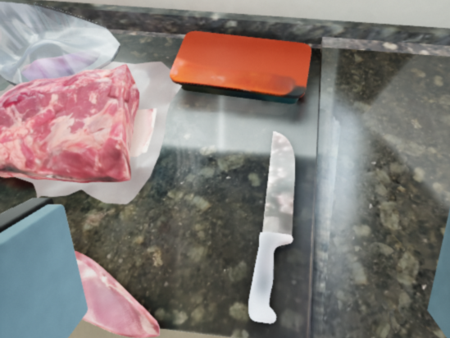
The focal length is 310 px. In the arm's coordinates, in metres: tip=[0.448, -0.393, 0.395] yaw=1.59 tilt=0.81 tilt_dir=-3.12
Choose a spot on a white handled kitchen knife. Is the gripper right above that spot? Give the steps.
White handled kitchen knife: at (278, 210)
Where the gripper would land: (262, 331)
Error right in the image ≈ 0.026 m
Error up in the image ≈ 0.183 m
Image right, in the arm's axes = (cos(yaw), sin(yaw)) = (cos(1.59), sin(1.59)) = (-0.019, 1.000)
Image up, in the arm's axes = (-sin(yaw), cos(yaw)) = (-1.000, -0.019)
Move = error right × image right + error up × image up = 0.026 × (-0.019, 1.000) + 0.183 × (-1.000, -0.019) = (-0.183, 0.023) m
New position = tip + move = (0.448, -0.393) + (-0.183, 0.023) = (0.265, -0.370) m
Length of the move = √((-0.183)² + 0.023²) = 0.184 m
Lined up (within 0.02 m)? 0.184 ≥ 0.02, so no
